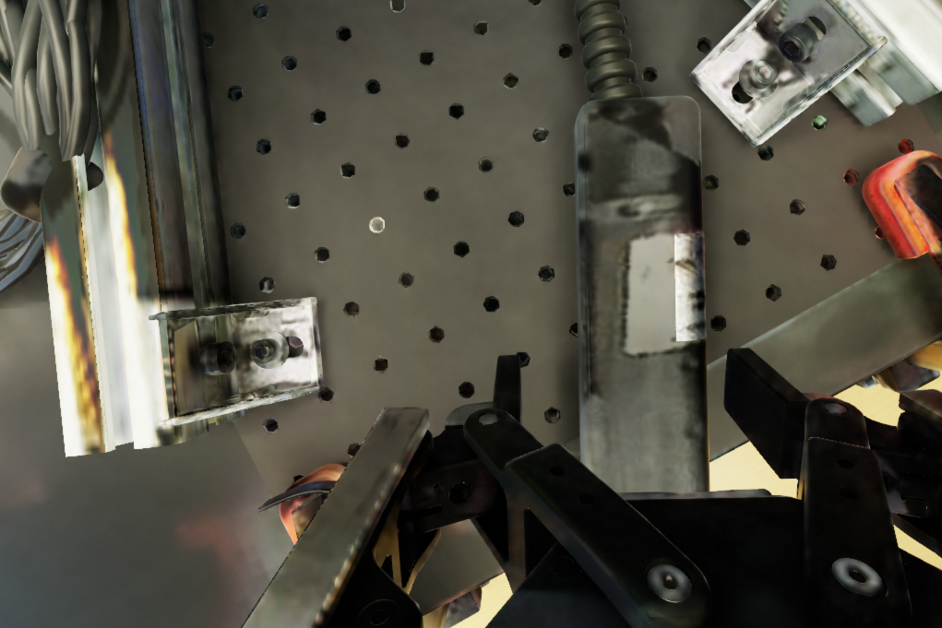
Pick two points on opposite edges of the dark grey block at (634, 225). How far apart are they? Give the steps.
True size ≈ 4.4 cm
Endpoints: (575, 227), (702, 224)
Size in pixels = √((702 - 575)² + (227 - 224)²) = 127 px
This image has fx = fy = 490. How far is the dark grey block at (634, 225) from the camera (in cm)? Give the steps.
Distance = focal length × true size / size in pixels = 490 × 4.4 / 127 = 17.0 cm
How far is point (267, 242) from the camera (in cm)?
20.2
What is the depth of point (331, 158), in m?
0.202
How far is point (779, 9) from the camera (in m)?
0.179
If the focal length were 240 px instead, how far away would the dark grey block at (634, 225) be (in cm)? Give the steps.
Distance = focal length × true size / size in pixels = 240 × 4.4 / 127 = 8.3 cm
